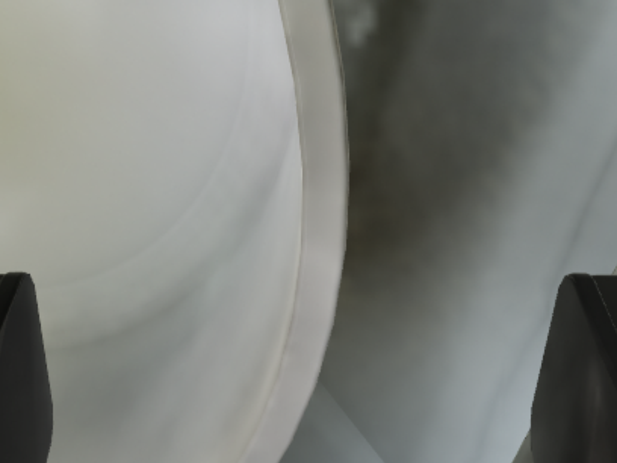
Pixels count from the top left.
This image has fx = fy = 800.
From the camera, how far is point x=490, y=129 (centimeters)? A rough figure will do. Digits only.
22
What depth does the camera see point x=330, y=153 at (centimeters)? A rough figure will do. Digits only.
10
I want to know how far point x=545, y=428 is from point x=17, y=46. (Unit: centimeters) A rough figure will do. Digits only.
18
